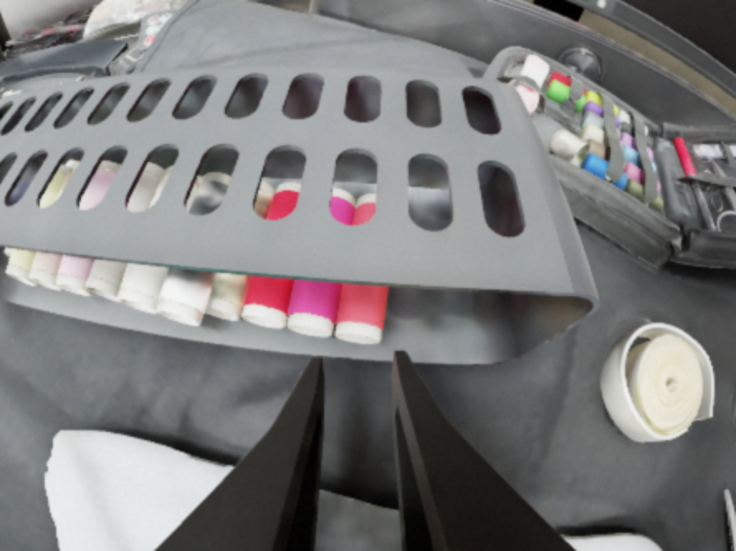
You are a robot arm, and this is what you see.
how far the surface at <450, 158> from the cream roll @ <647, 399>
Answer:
roughly 13.0 centimeters
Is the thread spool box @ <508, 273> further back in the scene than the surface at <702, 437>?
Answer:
nope
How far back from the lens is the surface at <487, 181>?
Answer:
roughly 16.7 centimeters
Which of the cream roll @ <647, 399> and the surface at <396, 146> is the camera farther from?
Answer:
the cream roll @ <647, 399>
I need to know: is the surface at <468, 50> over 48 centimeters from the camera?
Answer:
nope
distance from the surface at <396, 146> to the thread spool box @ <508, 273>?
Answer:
roughly 4.4 centimeters
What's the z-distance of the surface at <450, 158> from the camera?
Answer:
roughly 9.7 centimeters
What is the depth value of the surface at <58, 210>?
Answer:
roughly 8.4 centimeters
